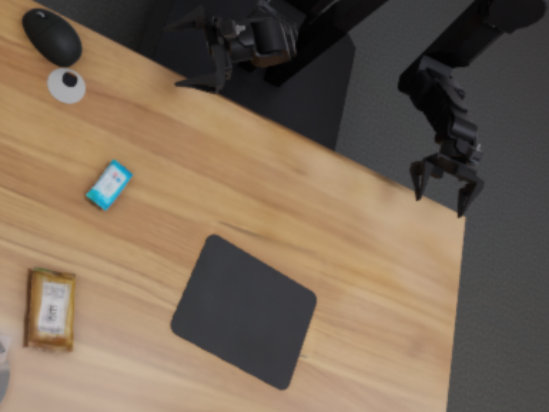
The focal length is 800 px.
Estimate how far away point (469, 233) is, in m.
2.930
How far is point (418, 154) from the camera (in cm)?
291.3
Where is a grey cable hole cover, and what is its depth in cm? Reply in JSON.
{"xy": [59, 94], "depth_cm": 141.6}
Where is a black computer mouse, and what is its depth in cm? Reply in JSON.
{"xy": [67, 47], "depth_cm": 141.2}
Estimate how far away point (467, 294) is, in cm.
282.9
